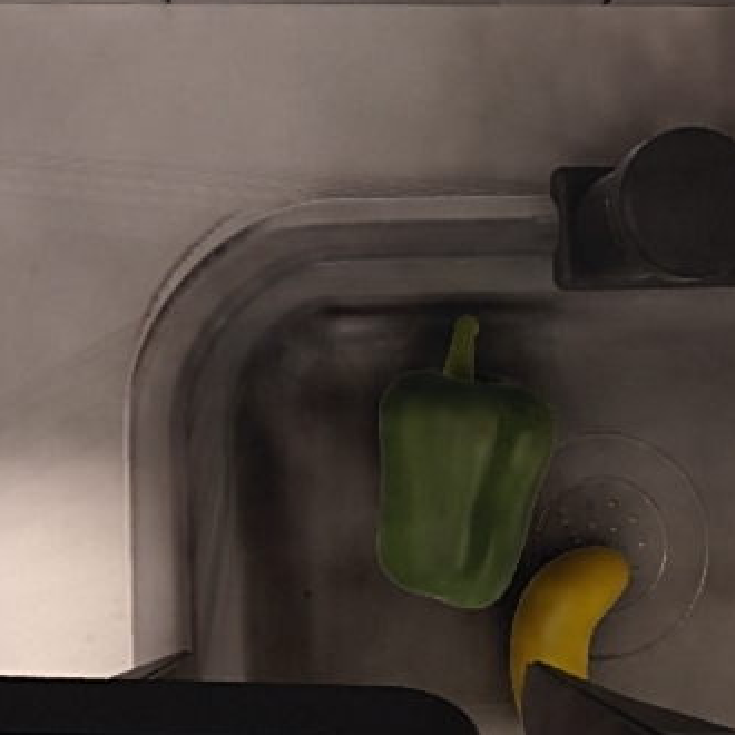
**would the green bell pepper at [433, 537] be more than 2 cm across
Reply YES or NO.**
YES

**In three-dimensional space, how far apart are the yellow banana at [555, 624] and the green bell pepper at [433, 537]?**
About 4.9 cm

